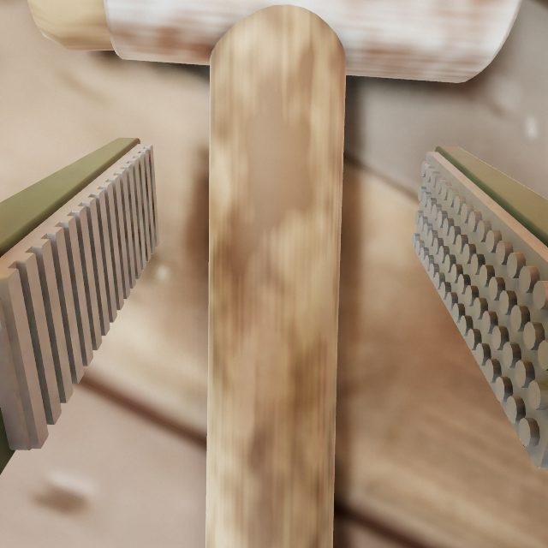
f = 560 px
Looking at this photo, what's the depth of point (x=237, y=71)? I need it in mm.
=> 118 mm
How far is point (x=403, y=63) from where the picture was taken? I need it in mm.
=> 132 mm
Could you estimate how far point (x=215, y=459) is from the camera? I need it in mm.
=> 122 mm
Point (x=319, y=10): less than 80 mm from camera?
=> No
What's the range from the camera to point (x=233, y=190)? I need it in mm.
=> 119 mm
What's the distance from my viewpoint to point (x=232, y=55)? I need it in mm.
=> 119 mm
